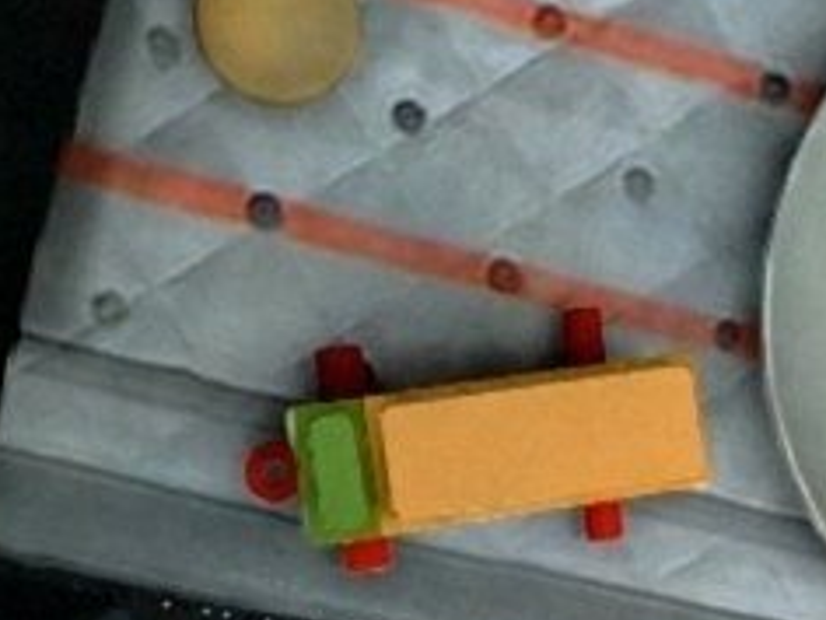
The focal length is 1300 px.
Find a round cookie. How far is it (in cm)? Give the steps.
Location: (295, 15)
Endpoints: (192, 22), (364, 22)
Size in the image = 364 − 192 = 172 px
True size ≈ 4.2 cm
Depth = focal length × true size / size in the image = 1300 × 4.2 / 172 = 31.7 cm
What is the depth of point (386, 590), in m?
0.33
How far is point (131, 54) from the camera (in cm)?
32.0
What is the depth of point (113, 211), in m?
0.32
